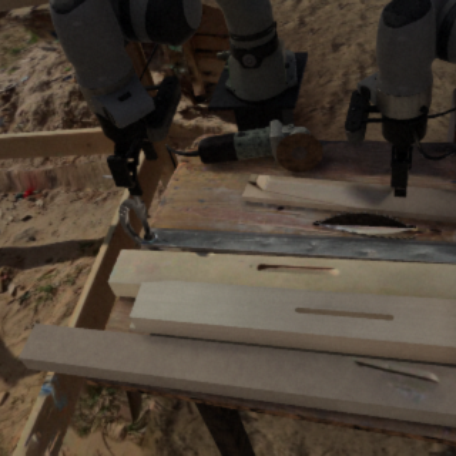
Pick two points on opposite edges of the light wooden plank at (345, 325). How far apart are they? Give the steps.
Actual size ≈ 9.6 cm
Edges: (343, 353), (348, 292)
Size in the image = √((348 − 343)² + (353 − 292)²) = 61 px
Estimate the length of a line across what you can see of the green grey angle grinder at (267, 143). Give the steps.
Actual size ≈ 27.5 cm
Edges: (204, 138), (323, 149)
Size in the image = √((323 − 204)² + (149 − 138)²) = 120 px
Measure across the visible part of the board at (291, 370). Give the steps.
Actual size ≈ 8.3 cm
Edges: (287, 404), (294, 350)
Size in the image = √((294 − 287)² + (404 − 350)²) = 54 px
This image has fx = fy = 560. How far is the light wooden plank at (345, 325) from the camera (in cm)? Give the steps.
Depth = focal length × actual size ÷ size in the image = 560 × 9.6 ÷ 61 = 88.1 cm
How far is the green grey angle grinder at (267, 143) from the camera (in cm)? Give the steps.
Depth = focal length × actual size ÷ size in the image = 560 × 27.5 ÷ 120 = 128.3 cm
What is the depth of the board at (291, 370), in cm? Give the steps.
Depth = focal length × actual size ÷ size in the image = 560 × 8.3 ÷ 54 = 86.1 cm
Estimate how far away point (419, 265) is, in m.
0.949
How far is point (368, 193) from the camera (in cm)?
112.5
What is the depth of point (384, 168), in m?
1.182
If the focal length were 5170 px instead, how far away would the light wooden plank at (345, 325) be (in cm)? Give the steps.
Depth = focal length × actual size ÷ size in the image = 5170 × 9.6 ÷ 61 = 813.6 cm
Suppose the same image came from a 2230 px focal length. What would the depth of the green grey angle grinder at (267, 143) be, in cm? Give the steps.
Depth = focal length × actual size ÷ size in the image = 2230 × 27.5 ÷ 120 = 511.0 cm
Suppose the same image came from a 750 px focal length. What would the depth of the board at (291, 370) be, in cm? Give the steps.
Depth = focal length × actual size ÷ size in the image = 750 × 8.3 ÷ 54 = 115.3 cm
